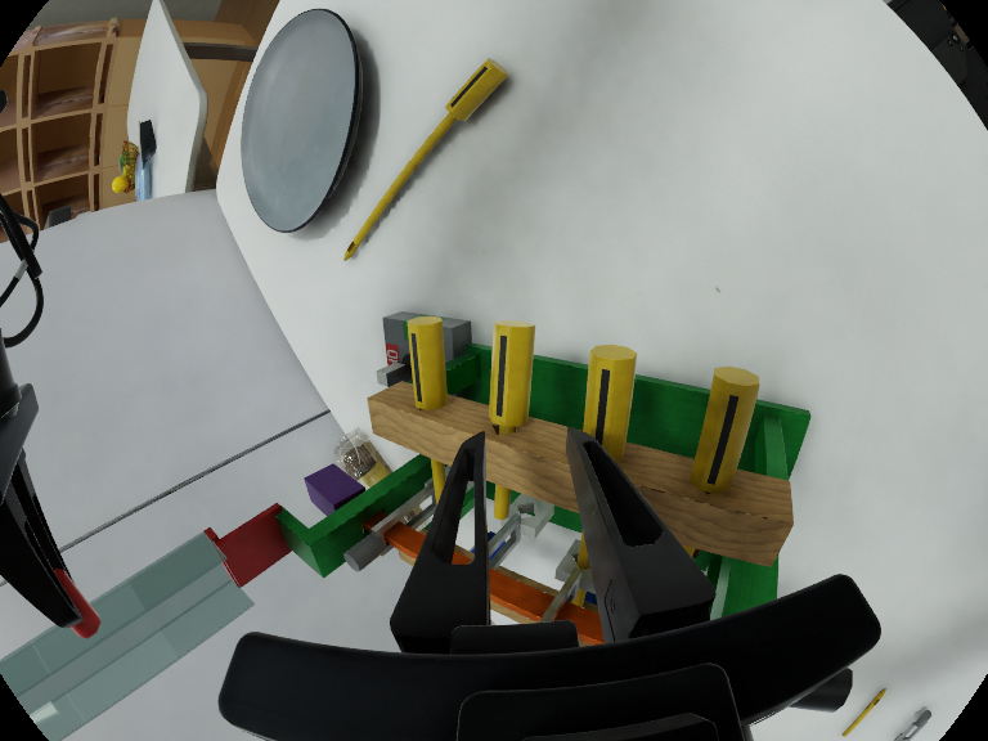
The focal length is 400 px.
Q1. Side offset from my fingertips to the grey plate at (296, 143) (cm)? A rough figure will do.
A1. left: 20 cm

Q2. Estimate how far the surface at (712, 200) sits to the left or right of the gripper tips. Measure in cm. A rough figure will do.
A2. right: 10 cm

Q3. To center the surface at (138, 476) on the gripper's axis, what sideways and vertical motion is required (cm)? A rough figure will do.
A3. left: 34 cm; down: 13 cm

Q4. In the eye-in-hand camera, how far vertically is the grey plate at (296, 143) from the gripper's approach line (cm)? A rough figure will do.
A4. up: 12 cm

Q5. How big a vertical shift, in the gripper frame, aims the gripper at the surface at (712, 200) (cm)? A rough figure will do.
A5. up: 7 cm

Q6. how far forward along the tool axis is the yellow peg at (517, 373) relative to the finger tips
Measure in cm. A rough figure will do.
A6. 4 cm

Q7. Please give the horizontal and the vertical move that line up the jaws with the surface at (726, 19). Measure in cm. A rough figure will do.
A7. right: 11 cm; up: 18 cm

